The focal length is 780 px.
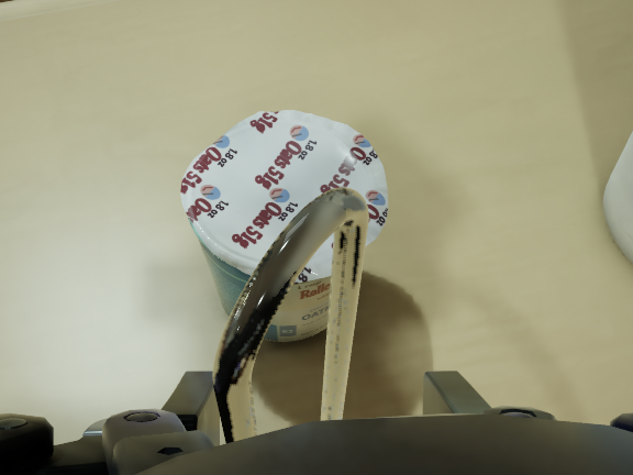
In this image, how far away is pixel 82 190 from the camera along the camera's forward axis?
46.0 cm

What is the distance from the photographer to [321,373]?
0.399 m

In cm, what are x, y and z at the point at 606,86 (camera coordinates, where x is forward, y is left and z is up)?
(51.6, -18.8, 9.8)

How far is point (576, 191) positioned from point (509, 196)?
40mm

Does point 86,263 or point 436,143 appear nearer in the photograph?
point 86,263

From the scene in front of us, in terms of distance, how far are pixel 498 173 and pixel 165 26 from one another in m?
0.249

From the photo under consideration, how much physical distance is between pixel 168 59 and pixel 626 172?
295mm

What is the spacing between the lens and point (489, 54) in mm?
531

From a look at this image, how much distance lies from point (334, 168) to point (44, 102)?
232 millimetres

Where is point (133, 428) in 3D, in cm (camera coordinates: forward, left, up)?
(11.2, 2.6, -2.8)

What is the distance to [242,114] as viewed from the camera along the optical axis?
49.6 centimetres

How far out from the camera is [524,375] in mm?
401

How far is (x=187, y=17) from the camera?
0.546 m

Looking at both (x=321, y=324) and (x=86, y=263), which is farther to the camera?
(x=86, y=263)

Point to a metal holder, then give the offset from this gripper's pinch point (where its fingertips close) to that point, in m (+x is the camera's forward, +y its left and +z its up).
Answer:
(285,253), offset (-0.064, 0.005, 0.036)

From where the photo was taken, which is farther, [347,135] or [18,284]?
[18,284]

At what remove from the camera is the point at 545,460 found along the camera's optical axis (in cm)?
2.8

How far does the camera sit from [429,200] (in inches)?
18.16
